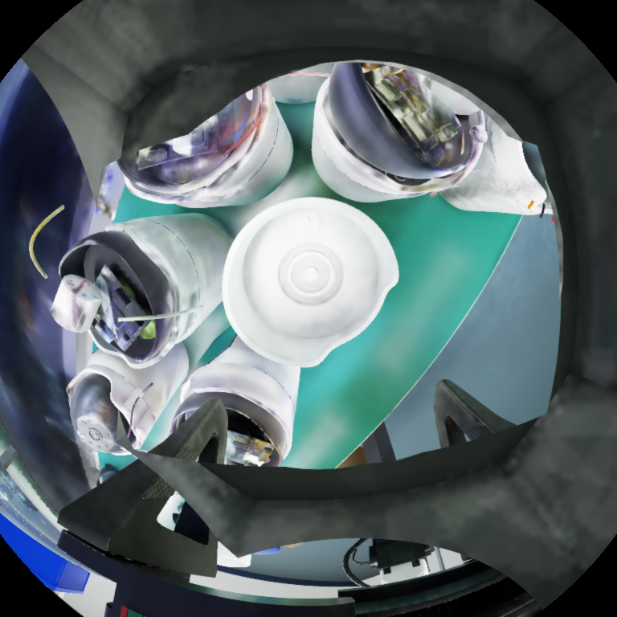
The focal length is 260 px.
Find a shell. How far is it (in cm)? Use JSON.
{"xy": [109, 263], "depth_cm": 10.8}
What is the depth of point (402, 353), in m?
0.268
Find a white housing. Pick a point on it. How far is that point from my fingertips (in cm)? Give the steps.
Where the fingertips would meet: pixel (330, 402), depth ≈ 10.4 cm
White housing: pixel (304, 279), depth ≈ 15.7 cm
Ahead = object depth − fingertip depth = 15.7 − 10.4 = 5.3 cm
Right of the fingertips ≈ -1.2 cm
Down from the fingertips ≈ -5.6 cm
Distance = √(ahead² + right² + down²) = √(5.3² + (-1.2)² + (-5.6)²) = 7.8 cm
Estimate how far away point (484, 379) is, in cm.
120.4
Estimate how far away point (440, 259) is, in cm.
23.1
